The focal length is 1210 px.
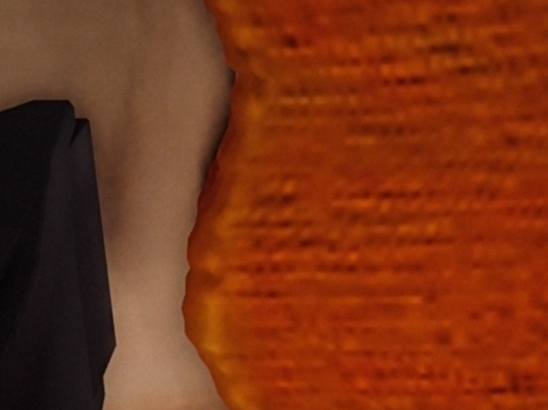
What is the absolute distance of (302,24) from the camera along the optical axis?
0.258 feet

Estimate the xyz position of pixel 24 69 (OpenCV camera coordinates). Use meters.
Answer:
(-0.018, -0.010, 0.088)

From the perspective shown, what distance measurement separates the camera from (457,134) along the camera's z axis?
0.083m

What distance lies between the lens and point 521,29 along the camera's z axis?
7.9 cm

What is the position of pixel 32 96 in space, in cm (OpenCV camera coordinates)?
(-1.8, -0.8, 8.9)

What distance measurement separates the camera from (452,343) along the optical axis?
0.092 meters

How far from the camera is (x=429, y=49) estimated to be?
8.0 centimetres

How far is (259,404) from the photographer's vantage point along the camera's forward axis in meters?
0.097

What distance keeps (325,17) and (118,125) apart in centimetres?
2.0

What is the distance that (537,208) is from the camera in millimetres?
86

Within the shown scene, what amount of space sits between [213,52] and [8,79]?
0.015 m

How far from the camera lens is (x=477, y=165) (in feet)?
0.277

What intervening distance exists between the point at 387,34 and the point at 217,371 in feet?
0.102

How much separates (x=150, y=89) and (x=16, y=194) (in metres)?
0.023

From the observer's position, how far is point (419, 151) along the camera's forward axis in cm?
8.4

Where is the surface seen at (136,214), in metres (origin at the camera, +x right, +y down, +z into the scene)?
(-0.011, 0.001, 0.095)
